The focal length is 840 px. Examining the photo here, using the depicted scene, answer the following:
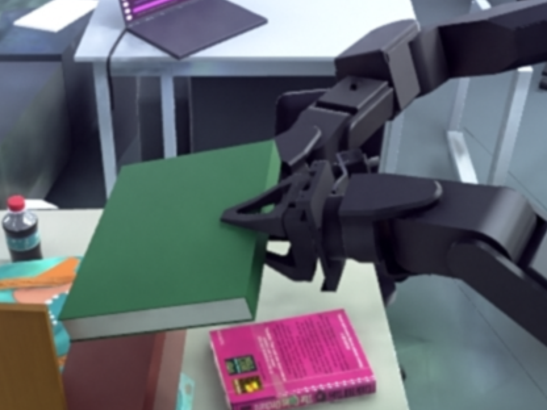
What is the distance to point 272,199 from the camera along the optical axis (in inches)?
29.90

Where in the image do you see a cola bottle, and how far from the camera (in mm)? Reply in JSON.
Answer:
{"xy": [25, 250], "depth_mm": 1495}

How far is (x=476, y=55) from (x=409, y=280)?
1.498 metres

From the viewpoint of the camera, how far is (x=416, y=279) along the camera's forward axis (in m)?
2.687

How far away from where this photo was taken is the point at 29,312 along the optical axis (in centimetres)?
64.0

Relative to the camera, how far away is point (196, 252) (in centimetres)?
73.5

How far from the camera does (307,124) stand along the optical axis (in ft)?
3.535

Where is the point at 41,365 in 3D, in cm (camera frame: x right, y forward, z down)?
(-18.7, 67.6, 13.0)

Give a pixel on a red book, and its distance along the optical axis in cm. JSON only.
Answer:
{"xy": [163, 404], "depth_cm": 80.0}

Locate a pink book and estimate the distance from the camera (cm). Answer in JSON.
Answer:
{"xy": [307, 371], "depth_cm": 134.6}

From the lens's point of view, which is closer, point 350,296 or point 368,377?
point 368,377

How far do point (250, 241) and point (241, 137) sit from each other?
185.8 centimetres

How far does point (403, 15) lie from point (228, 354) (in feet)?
4.795

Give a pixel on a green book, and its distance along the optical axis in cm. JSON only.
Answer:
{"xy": [147, 260], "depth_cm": 74.5}

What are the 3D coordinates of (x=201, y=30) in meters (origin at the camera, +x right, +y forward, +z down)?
(-0.199, 2.342, -0.484)

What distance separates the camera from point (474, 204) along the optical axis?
671mm

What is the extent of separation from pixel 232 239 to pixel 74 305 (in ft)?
0.482

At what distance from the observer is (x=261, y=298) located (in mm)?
1514

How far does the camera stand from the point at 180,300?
2.260 feet

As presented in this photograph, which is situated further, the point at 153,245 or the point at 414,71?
the point at 414,71

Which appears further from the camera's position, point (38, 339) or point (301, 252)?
point (301, 252)
